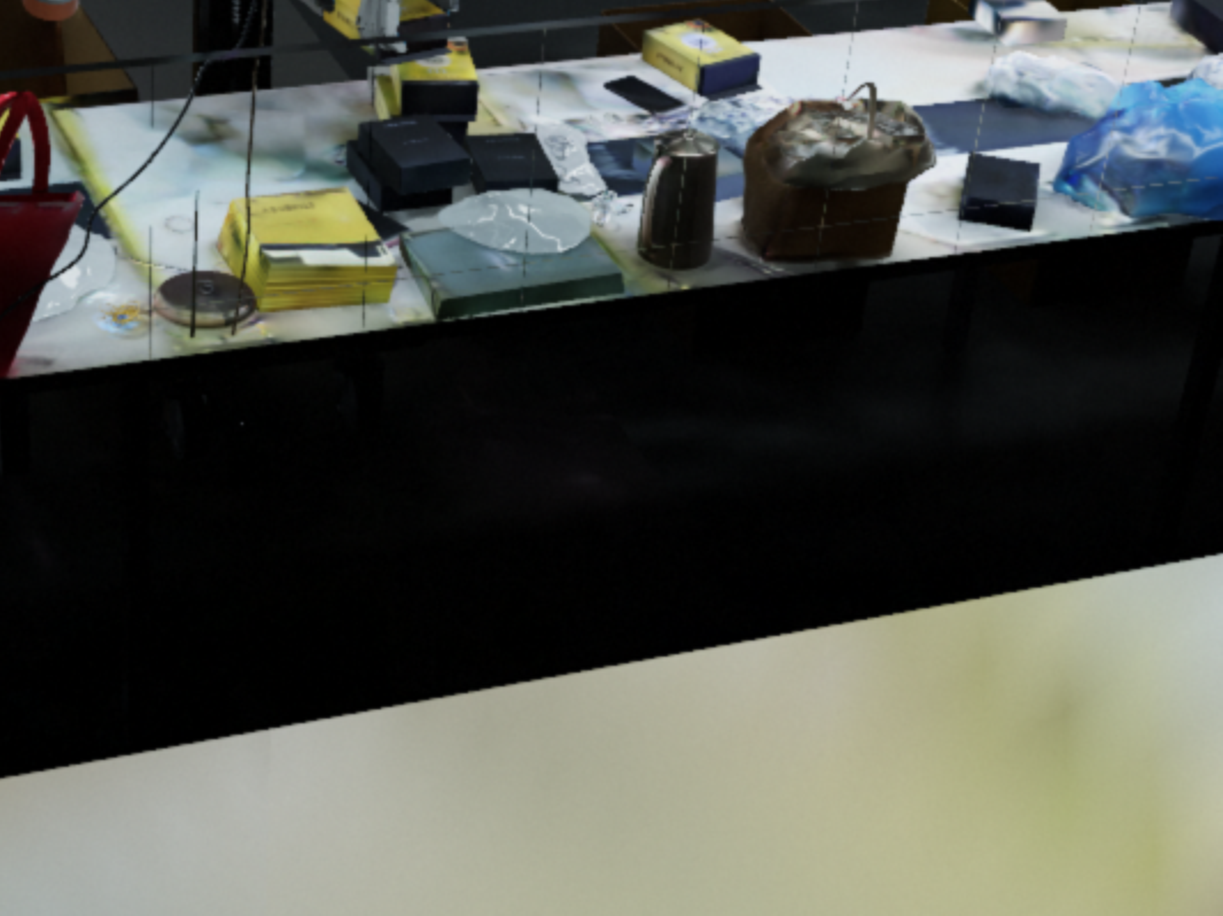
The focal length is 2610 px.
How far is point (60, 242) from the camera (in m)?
3.61
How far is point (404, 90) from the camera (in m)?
4.34
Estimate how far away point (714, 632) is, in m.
4.52
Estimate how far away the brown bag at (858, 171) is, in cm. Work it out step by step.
Real size ≈ 29.1 cm
Edges: (743, 178), (928, 168)
Size in the image = √((928 - 743)² + (178 - 168)²) = 185 px
Distance = focal length · real size / size in the image = 2610 · 29.1 / 185 = 410.5 cm
